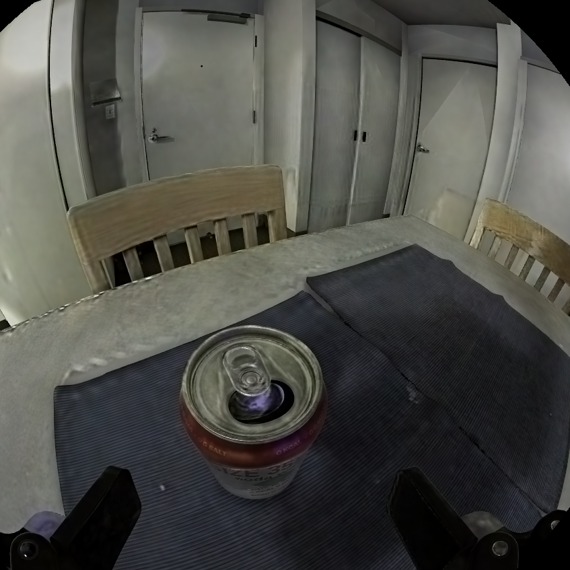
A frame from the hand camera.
Question: Out of the chair at (x=538, y=235) and the grey placemat at (x=462, y=355), which is closer in? Tell me briefly.
Answer: The grey placemat, by the look of it.

Question: does the camera sit more than 1 m from point (x=397, y=245)
Yes or no?
Answer: no

Question: What is the depth value of point (x=160, y=522), in m? Tell me briefly.
Answer: Roughly 0.11 m.

Question: Depth reading at point (x=453, y=270), in m? Answer in a sentence.
Answer: That's 0.44 m.

